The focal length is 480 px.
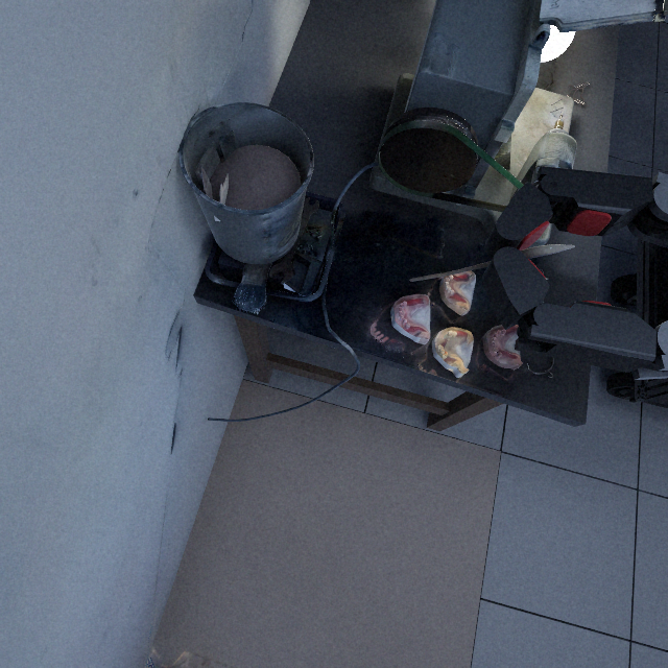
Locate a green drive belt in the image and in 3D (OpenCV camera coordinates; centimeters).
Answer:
(469, 144), at (17.5, -24.6, 62.1)

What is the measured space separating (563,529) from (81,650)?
1.22m

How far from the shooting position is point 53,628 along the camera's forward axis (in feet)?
1.92

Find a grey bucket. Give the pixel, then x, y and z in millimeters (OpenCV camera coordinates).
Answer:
[261,213], at (-83, -138, 548)

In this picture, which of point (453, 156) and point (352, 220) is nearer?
point (453, 156)

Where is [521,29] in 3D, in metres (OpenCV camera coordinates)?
(0.243, -0.394, 0.620)

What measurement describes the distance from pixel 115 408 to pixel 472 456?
3.598 feet

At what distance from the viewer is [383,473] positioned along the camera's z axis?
137.2cm

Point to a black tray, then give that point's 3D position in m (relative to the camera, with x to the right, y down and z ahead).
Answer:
[338,219], at (0.008, -0.186, 0.779)

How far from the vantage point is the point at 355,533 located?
51.74 inches

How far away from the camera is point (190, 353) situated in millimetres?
832

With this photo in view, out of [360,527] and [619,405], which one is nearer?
[360,527]

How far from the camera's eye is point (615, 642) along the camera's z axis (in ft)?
4.20

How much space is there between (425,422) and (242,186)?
1.01 m

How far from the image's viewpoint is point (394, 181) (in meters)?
0.73

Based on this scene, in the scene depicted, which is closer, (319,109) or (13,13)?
(13,13)

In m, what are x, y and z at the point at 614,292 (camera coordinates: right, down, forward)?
(0.901, -0.133, 1.539)

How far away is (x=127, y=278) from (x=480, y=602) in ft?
4.12

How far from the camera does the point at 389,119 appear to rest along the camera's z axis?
838 millimetres

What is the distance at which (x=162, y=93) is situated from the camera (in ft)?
1.60
